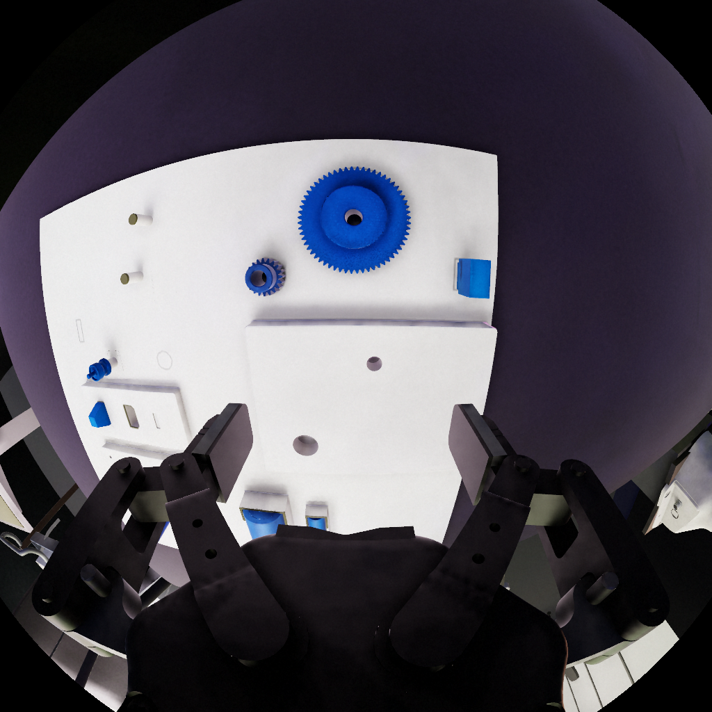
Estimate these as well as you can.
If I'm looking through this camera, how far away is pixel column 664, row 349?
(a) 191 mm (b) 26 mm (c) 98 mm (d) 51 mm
a
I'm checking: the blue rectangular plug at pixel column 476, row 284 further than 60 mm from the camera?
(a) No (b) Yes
b
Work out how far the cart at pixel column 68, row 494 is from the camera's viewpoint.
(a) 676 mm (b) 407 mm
a
